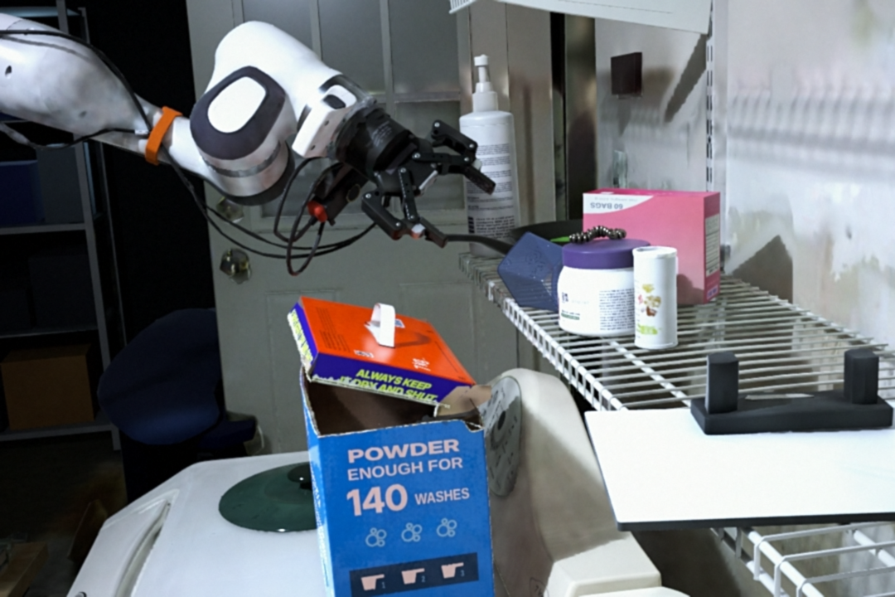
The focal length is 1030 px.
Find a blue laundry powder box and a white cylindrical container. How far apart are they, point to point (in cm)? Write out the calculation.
Blue laundry powder box: at (384, 468), depth ≈ 98.2 cm
White cylindrical container: at (651, 273), depth ≈ 94.9 cm
Offset in the image plane ≈ 31.3 cm
Depth offset = 98.2 - 94.9 = 3.3 cm
Straight-line distance = √(offset in the image plane² + depth offset²) = √(31.3² + 3.3²) = 31.5 cm
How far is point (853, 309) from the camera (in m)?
1.081
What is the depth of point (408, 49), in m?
2.607
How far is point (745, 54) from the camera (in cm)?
129.4
